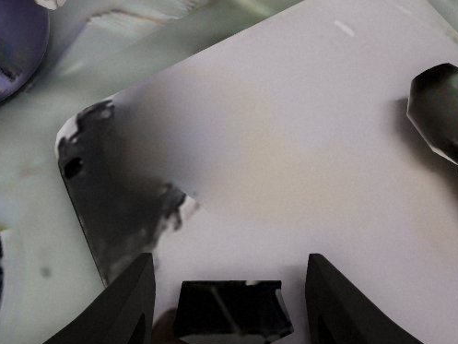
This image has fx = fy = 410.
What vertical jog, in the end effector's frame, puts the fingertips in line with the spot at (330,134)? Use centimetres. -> 2.1 cm up.
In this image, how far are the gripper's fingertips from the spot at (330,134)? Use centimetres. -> About 5.5 cm.
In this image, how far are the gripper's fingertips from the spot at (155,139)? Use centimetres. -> About 4.9 cm.
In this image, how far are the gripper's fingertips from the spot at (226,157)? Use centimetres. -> About 3.7 cm.
